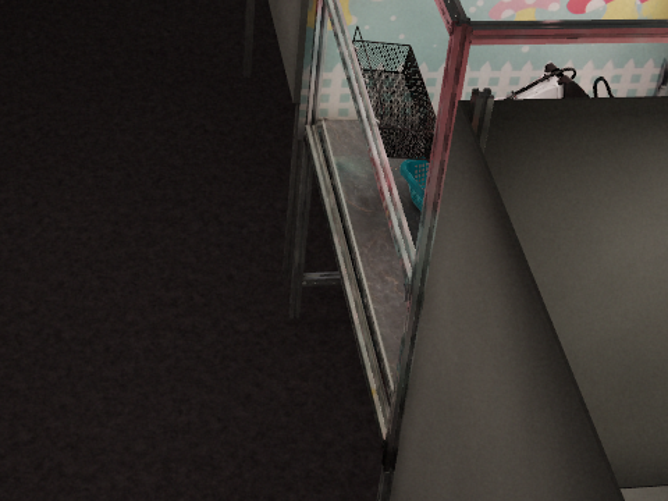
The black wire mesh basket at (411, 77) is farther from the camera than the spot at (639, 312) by 2.3 ft.
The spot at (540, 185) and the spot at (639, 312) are 1.3 ft apart.
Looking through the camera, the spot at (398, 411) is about 9.4 ft away.
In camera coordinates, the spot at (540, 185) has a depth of 7.8 ft.
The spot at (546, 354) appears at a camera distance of 6.1 ft.
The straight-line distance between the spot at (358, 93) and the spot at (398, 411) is 2.5 ft.
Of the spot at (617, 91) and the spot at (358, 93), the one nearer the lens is the spot at (358, 93).
